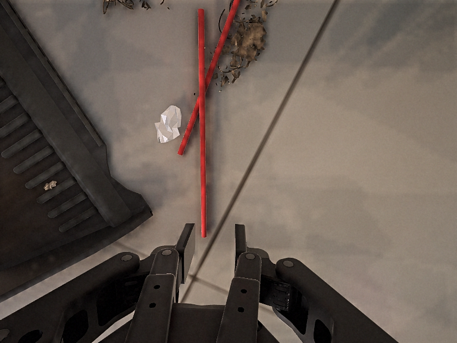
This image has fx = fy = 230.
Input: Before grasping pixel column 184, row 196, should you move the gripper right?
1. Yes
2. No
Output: 2. No
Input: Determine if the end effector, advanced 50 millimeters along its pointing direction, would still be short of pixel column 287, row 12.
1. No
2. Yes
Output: 2. Yes
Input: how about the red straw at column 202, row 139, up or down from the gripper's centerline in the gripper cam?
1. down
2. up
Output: 2. up
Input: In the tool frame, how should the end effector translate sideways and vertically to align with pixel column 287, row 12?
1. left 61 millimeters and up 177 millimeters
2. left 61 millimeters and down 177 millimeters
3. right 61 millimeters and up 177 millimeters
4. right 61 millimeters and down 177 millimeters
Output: 3. right 61 millimeters and up 177 millimeters
